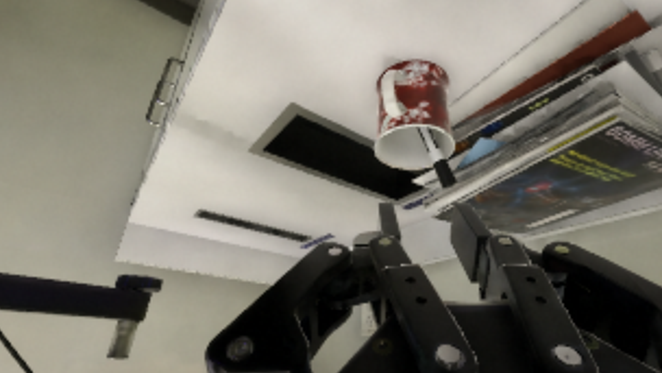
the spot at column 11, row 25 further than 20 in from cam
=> yes
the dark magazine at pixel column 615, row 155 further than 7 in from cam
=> yes
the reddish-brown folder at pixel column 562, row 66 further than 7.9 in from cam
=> yes
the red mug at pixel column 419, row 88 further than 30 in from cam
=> no
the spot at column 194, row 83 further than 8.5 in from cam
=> yes
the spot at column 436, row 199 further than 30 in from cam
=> no
